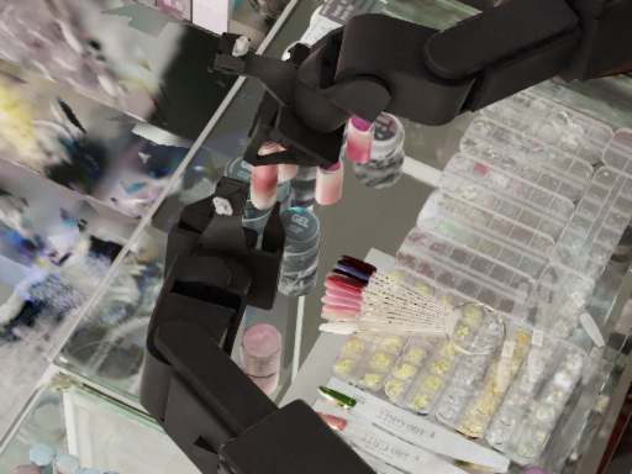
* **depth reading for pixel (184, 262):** 1.69 m
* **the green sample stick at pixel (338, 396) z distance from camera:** 1.73 m
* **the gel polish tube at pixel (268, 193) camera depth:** 1.80 m
